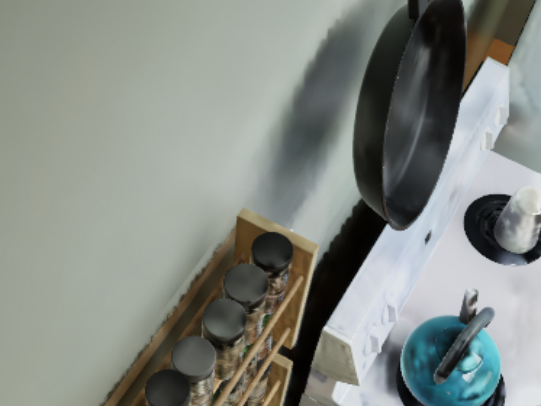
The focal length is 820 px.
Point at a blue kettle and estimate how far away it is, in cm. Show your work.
Pixel: (437, 384)
Opposite edges: (428, 319), (488, 398)
Size in the image = sqrt((488 - 428)^2 + (398 - 319)^2) = 99 px
Actual size: about 18.8 cm
Depth = focal length * actual size / size in the image = 820 * 18.8 / 99 = 155.7 cm
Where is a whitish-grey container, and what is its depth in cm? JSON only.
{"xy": [518, 231], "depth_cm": 174.0}
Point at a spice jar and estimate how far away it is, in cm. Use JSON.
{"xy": [173, 399], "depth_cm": 77.8}
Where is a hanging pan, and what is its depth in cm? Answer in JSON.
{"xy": [416, 152], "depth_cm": 107.3}
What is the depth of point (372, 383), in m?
1.62
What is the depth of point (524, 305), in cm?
174.8
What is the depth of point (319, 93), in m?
0.98
